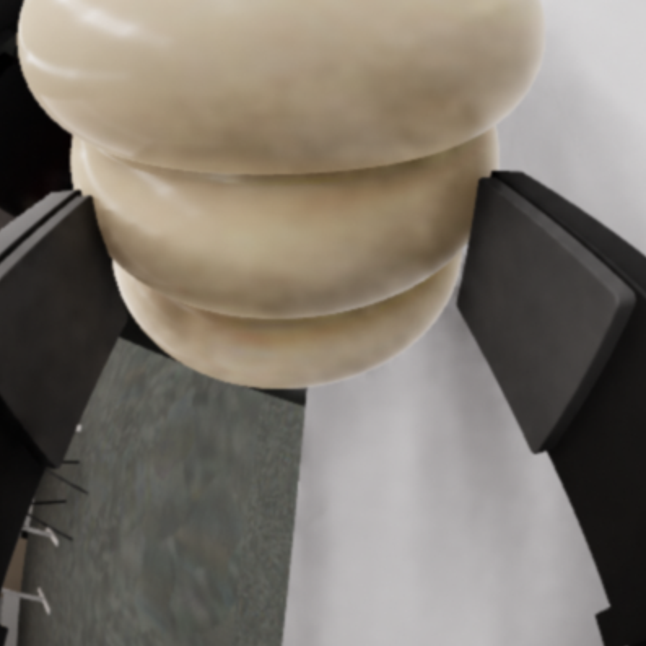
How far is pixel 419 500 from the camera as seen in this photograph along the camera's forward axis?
13.9cm

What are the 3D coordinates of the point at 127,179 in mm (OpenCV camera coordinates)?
(-29, -20, 50)

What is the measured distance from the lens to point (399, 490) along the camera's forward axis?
0.147 m

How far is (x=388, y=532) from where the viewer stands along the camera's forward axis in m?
0.141

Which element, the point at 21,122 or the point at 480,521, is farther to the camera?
the point at 21,122

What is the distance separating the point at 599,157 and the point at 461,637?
0.633 feet

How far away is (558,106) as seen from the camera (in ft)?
0.487

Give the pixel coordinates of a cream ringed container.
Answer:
(240, 124)

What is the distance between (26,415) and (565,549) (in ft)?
0.463

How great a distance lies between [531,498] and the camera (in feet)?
0.364

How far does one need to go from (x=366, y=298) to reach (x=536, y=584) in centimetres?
11.5

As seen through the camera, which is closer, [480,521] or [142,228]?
[142,228]

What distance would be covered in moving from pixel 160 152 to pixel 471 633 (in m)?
0.160

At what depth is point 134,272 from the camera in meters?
0.062

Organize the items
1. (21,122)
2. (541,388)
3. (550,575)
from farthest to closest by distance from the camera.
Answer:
(21,122)
(550,575)
(541,388)

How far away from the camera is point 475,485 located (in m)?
0.127

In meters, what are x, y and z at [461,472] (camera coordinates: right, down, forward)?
(0.051, 0.057, 0.133)

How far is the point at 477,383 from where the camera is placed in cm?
14.3
